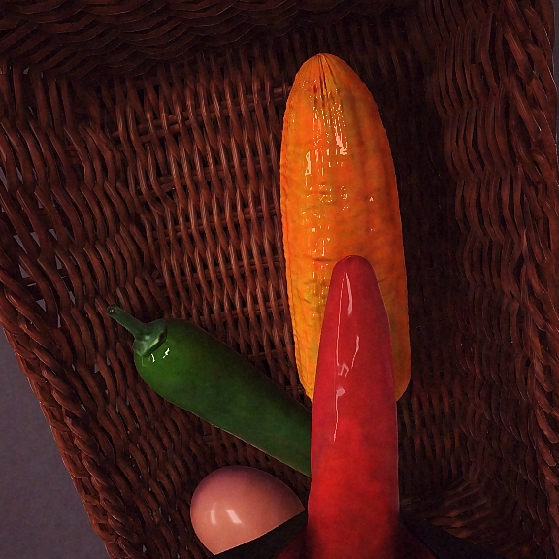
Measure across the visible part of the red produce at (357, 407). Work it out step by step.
Real span ≈ 2.6 cm
Endpoints: (312, 407), (396, 407)
Apparent span = 396 - 312 = 84 px
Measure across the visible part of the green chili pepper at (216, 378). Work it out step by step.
Real span ≈ 3.1 cm
Endpoints: (195, 415), (234, 350)
Apparent span = sqrt((234 - 195)^2 + (415 - 350)^2) = 76 px
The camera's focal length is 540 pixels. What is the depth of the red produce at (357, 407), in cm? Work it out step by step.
Distance from the camera = focal length * real span / apparent span = 540 * 2.6 / 84 = 16.7 cm
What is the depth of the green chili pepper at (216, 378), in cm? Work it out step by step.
Distance from the camera = focal length * real span / apparent span = 540 * 3.1 / 76 = 22.0 cm
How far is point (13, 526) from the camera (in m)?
0.301
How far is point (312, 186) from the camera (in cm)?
17.8
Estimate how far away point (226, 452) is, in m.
0.270
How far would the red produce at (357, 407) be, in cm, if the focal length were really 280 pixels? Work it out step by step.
Distance from the camera = focal length * real span / apparent span = 280 * 2.6 / 84 = 8.7 cm
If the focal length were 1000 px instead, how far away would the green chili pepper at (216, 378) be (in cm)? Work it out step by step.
Distance from the camera = focal length * real span / apparent span = 1000 * 3.1 / 76 = 40.8 cm
